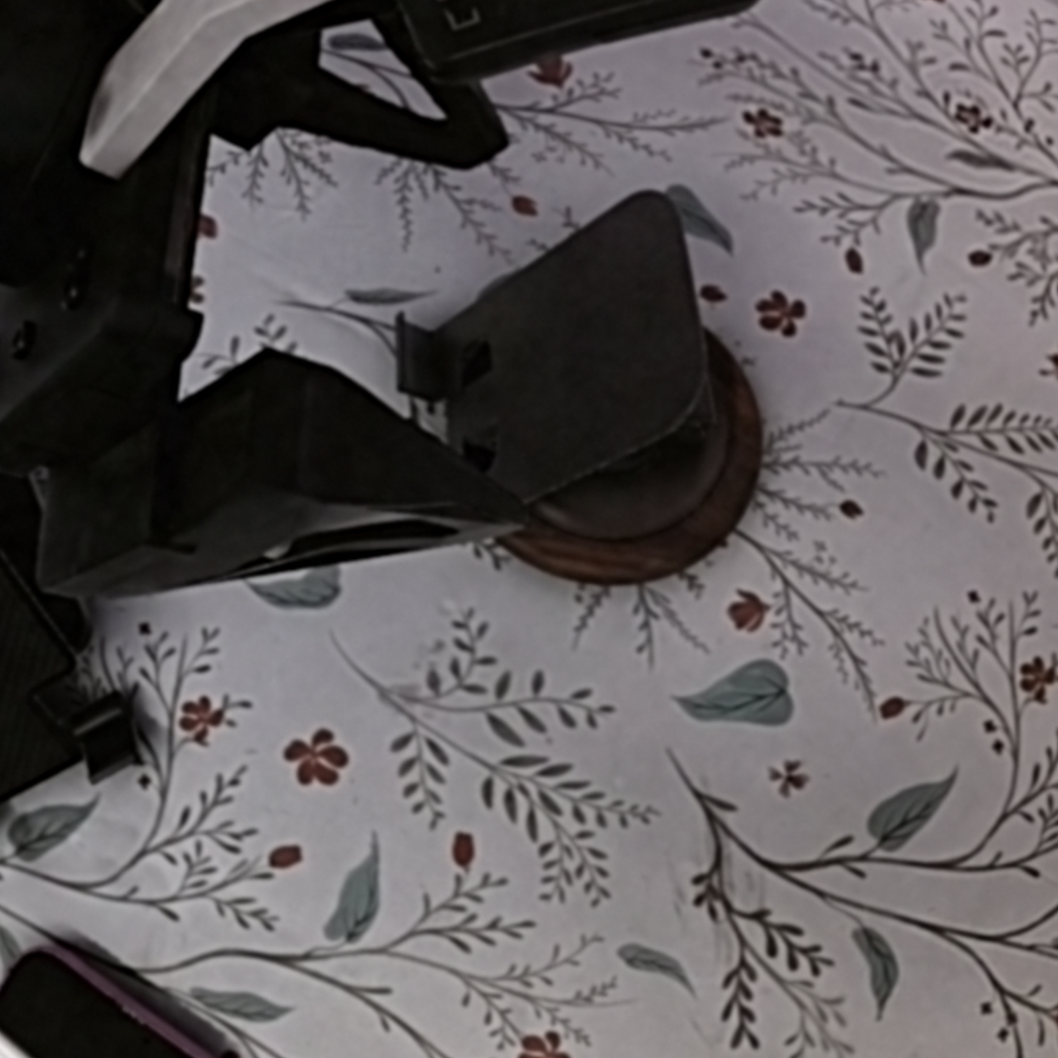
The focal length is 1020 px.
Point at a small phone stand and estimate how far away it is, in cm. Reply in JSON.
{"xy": [599, 385], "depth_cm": 24.5}
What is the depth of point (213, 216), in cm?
34.3
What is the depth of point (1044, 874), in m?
0.249
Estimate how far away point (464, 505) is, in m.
0.173
